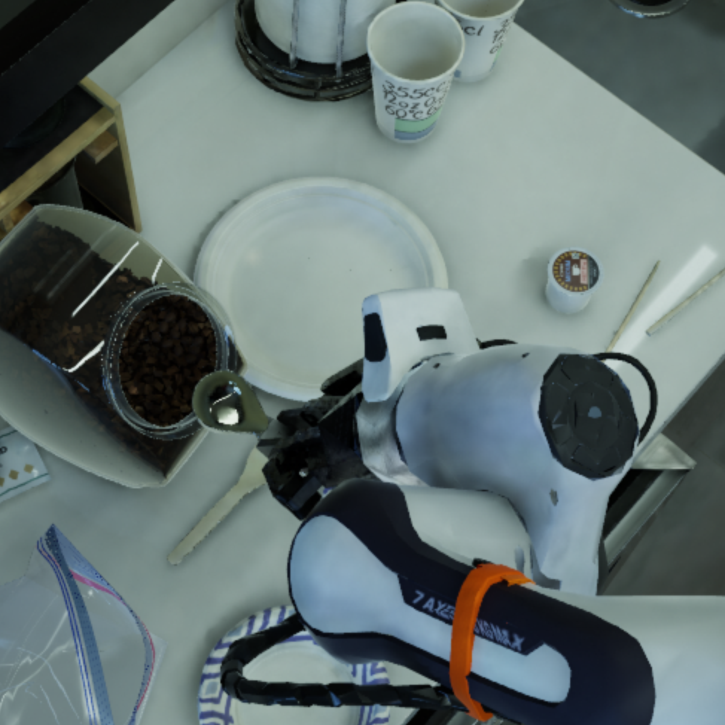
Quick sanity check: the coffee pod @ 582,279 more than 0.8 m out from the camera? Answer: yes
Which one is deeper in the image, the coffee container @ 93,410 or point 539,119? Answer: point 539,119
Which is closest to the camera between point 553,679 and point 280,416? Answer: point 553,679
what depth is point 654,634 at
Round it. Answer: 0.7 m
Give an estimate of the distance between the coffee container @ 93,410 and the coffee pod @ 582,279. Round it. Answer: 0.5 m
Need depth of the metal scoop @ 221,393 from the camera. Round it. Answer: 1.1 m
